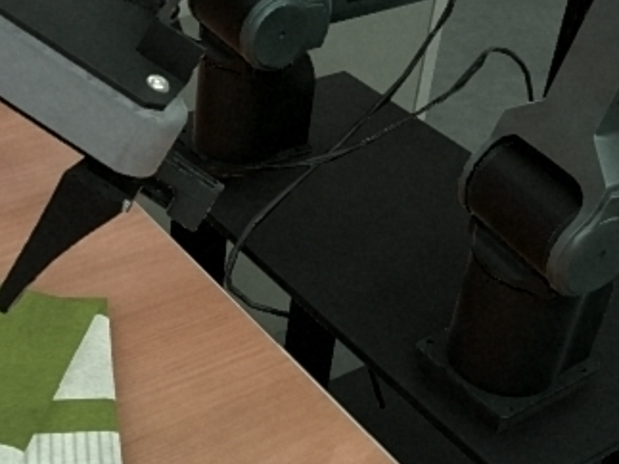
If I'm looking through this camera, how far away is point (200, 0) in cm? Format: JSON
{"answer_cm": 86.3}
what depth is point (386, 79) at
Use cm. Format: JSON
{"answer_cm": 171.6}
Looking from the camera, how much further away is point (328, 69) than point (240, 150) in cm? Format: JSON
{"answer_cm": 73.0}
is point (432, 277) closer than 100 cm to the camera
Format: JSON
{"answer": true}
the depth at point (547, 129) in cm? Format: JSON
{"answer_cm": 64.3}
